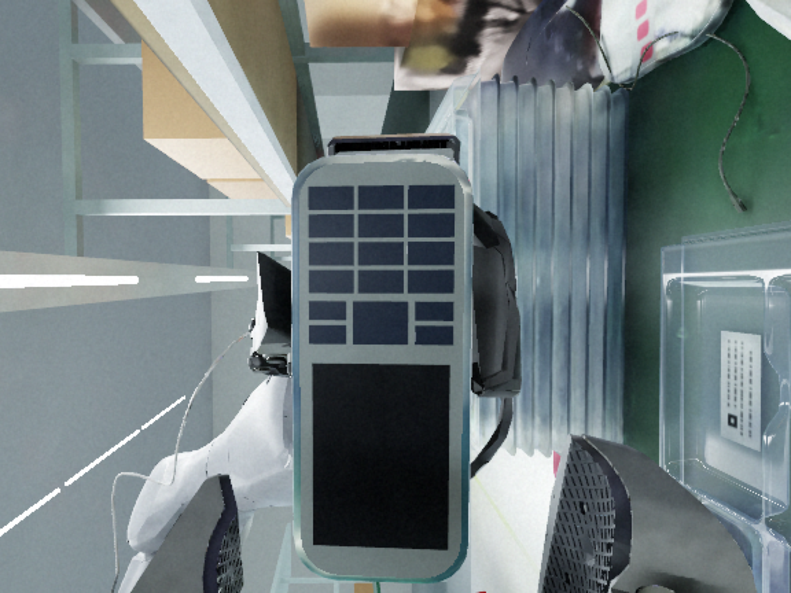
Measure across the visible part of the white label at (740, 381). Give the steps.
Real size ≈ 7.1 cm
Edges: (740, 333), (740, 444)
Size in the image = 444 - 333 = 111 px
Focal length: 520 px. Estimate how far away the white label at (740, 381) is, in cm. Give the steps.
Depth = focal length × real size / size in the image = 520 × 7.1 / 111 = 33.3 cm
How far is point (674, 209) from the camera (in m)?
0.404
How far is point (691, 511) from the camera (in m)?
0.083
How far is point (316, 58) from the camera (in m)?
1.470
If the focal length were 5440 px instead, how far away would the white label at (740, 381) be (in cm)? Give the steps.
Depth = focal length × real size / size in the image = 5440 × 7.1 / 111 = 348.0 cm
